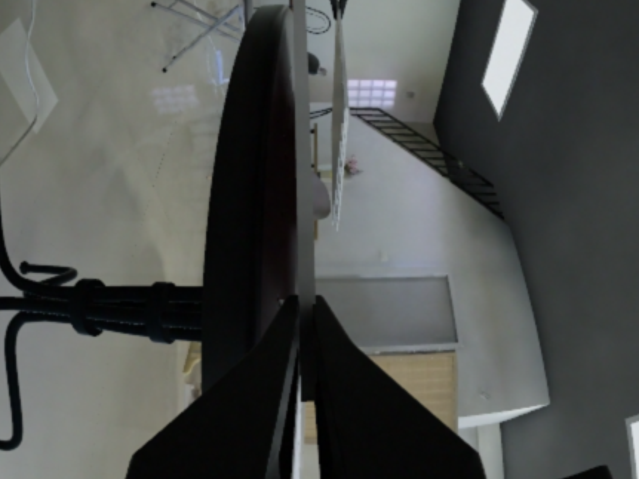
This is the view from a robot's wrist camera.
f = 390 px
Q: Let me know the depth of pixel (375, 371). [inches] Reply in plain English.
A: Pixel (375, 371) appears at a camera distance of 2.8 in.
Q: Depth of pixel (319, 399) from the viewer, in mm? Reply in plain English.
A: In this image, the depth of pixel (319, 399) is roughly 99 mm.
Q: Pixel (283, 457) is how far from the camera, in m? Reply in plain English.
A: Seen from the camera, pixel (283, 457) lies at a depth of 0.089 m.
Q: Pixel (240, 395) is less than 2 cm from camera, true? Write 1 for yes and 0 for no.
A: 0
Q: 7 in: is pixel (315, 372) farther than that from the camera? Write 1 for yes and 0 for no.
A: 0
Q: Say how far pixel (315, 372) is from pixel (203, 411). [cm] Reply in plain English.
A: The distance of pixel (315, 372) from pixel (203, 411) is about 5.0 cm.
